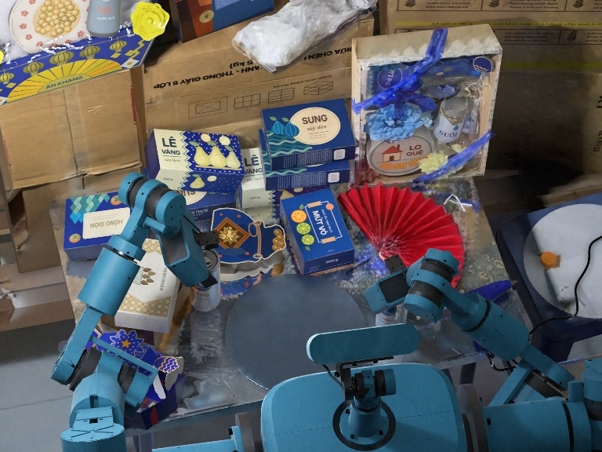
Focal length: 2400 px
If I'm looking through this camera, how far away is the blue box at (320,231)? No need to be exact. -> 4.3 m
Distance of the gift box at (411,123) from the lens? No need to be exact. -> 4.3 m
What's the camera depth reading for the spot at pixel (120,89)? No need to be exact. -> 4.1 m
